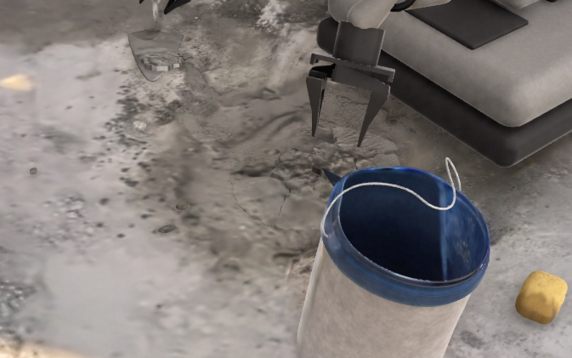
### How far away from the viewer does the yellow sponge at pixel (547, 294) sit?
~1.34 meters

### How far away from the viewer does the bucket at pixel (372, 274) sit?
~1.06 meters

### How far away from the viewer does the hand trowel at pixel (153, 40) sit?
~1.88 meters

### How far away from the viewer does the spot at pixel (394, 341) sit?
~1.13 meters

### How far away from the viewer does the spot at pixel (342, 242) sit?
~1.09 meters

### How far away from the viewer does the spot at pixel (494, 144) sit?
~1.51 meters

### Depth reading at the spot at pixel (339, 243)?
~1.10 meters

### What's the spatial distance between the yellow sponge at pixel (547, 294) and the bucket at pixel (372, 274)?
~0.40 meters

